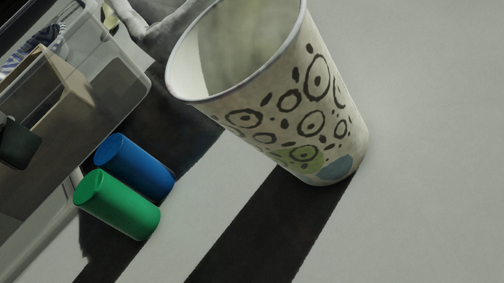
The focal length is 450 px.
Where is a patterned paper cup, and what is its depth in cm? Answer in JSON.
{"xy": [276, 49], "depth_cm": 29.1}
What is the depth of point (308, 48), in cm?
22.1
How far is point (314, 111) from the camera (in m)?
0.24
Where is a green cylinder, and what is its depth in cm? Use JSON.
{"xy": [125, 206], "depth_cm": 32.7}
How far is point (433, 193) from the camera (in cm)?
24.7
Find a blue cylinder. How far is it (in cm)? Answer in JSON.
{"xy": [156, 185], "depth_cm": 35.6}
